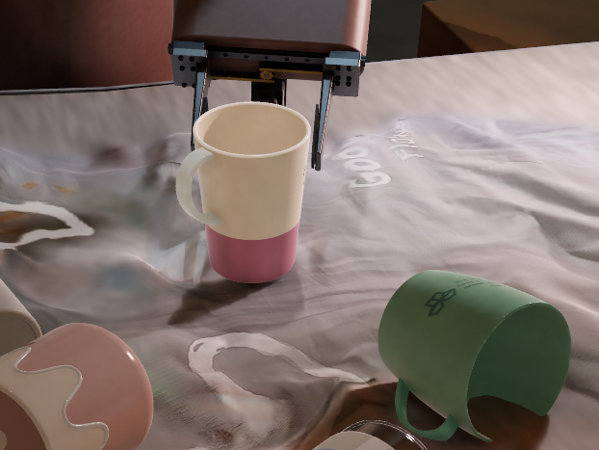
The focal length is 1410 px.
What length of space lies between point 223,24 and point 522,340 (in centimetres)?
32.6

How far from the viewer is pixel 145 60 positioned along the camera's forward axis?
1.304 metres

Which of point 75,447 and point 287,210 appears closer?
point 75,447

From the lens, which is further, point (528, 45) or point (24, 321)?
point (528, 45)

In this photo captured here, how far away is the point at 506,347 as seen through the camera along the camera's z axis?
906mm

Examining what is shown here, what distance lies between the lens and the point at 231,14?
1.038m

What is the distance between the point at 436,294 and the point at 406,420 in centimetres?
7.8

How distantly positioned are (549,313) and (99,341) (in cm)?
27.7

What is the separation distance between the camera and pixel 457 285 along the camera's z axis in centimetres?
85.7

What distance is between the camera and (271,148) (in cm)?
100.3

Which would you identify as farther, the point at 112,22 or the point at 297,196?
the point at 112,22

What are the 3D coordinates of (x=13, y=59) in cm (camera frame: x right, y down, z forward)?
(-26.2, -15.2, 128.9)

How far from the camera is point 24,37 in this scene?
1269 millimetres

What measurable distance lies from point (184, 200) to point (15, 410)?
200 millimetres

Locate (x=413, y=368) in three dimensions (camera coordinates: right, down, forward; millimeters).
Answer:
(69, 87, 852)

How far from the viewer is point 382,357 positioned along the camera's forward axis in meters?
0.889

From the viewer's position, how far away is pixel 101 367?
76.0cm
